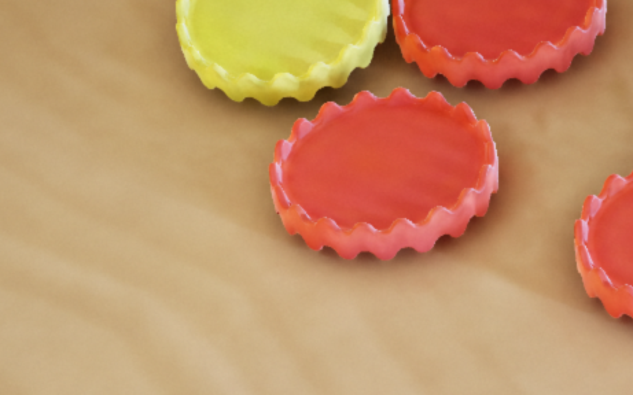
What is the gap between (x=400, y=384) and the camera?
14.54 inches

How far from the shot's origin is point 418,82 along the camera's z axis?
0.422 m

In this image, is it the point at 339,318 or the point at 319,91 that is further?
the point at 319,91

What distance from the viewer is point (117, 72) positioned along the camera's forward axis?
1.426ft

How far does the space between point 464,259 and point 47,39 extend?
0.091 m

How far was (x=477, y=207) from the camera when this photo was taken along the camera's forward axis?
0.391 meters

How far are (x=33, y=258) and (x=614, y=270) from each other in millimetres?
84

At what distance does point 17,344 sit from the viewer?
1.268ft

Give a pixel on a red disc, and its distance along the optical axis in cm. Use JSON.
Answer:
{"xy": [497, 14], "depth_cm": 42.4}

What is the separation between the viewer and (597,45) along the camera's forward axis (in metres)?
0.423

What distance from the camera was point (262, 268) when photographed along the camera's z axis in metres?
0.392

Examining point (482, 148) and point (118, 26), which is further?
point (118, 26)

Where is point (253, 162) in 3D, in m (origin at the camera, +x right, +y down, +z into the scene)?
(-0.009, -0.005, 0.412)

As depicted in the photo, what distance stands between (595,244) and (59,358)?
7.4 centimetres

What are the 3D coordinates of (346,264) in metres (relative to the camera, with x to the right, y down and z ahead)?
(0.004, 0.009, 0.390)

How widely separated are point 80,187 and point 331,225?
1.76 inches

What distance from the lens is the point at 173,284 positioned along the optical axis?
1.287 feet

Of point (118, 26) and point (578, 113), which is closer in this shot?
point (578, 113)
